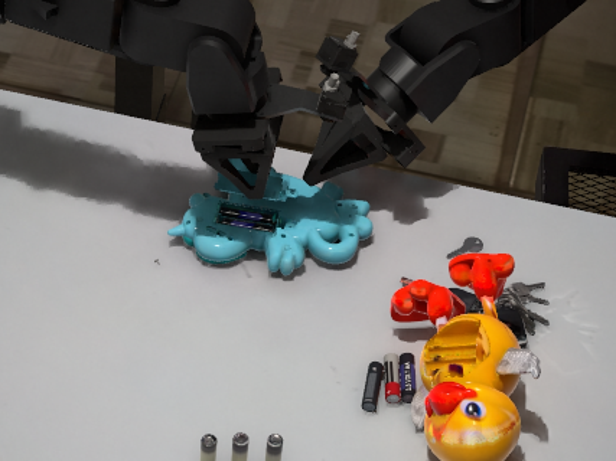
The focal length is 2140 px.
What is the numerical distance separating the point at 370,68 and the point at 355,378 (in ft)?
5.815

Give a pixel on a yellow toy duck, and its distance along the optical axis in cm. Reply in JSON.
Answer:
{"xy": [489, 359], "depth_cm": 185.0}

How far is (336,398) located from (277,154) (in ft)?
1.047

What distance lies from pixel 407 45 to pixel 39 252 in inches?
15.59

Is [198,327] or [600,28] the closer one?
[198,327]

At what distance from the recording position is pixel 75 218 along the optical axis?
2.044 metres

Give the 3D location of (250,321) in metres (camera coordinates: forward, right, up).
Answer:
(1.966, -0.053, -0.084)

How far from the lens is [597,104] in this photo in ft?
11.904

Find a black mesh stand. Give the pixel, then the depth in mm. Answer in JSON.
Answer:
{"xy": [590, 163], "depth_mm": 2583}

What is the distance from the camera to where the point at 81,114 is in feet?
7.048

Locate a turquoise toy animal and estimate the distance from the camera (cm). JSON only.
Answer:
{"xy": [225, 242], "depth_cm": 199.9}

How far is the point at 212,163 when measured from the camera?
1940mm

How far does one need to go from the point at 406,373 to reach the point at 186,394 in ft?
0.645

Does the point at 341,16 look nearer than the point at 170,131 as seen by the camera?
No

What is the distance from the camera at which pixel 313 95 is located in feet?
6.298

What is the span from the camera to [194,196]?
80.38 inches

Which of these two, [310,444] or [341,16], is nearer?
[310,444]

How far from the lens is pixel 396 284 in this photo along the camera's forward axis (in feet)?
6.606

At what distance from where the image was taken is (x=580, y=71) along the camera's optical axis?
3.687 meters

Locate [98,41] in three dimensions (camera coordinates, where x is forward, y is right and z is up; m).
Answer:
(1.877, -0.183, 0.166)
